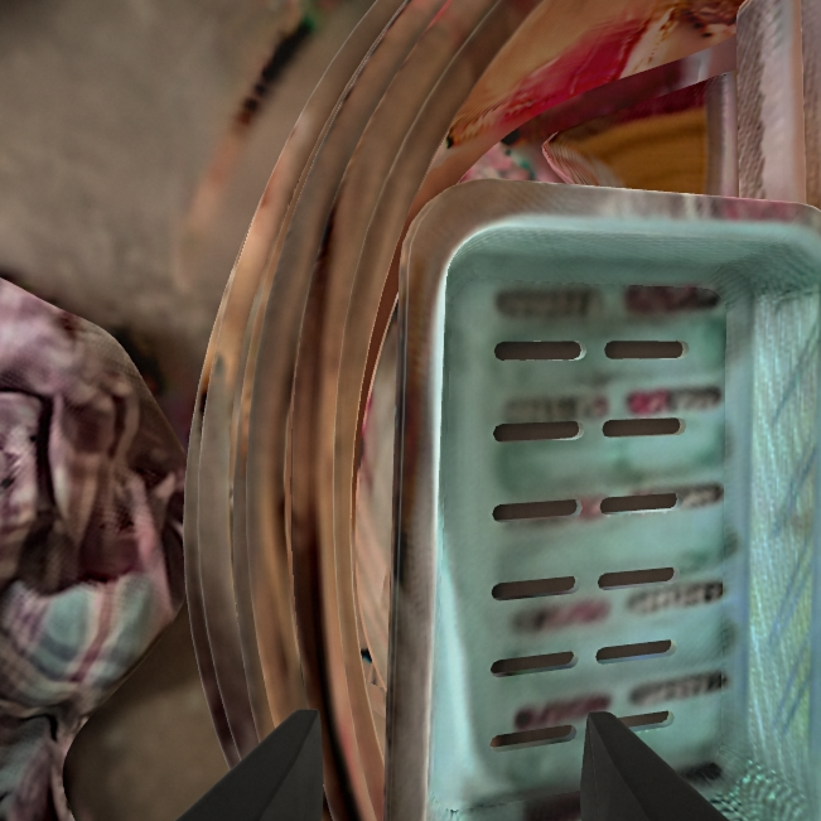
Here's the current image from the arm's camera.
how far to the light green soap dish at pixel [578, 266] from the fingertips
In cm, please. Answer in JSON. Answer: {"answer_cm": 10.1}
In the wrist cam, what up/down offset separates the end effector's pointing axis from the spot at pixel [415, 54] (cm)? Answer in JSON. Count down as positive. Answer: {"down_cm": -8.3}
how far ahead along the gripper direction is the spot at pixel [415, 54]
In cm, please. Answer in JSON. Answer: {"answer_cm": 13.9}
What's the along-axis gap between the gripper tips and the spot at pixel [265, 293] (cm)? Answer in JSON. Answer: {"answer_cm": 12.1}
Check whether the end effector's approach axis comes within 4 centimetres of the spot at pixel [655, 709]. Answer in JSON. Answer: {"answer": false}
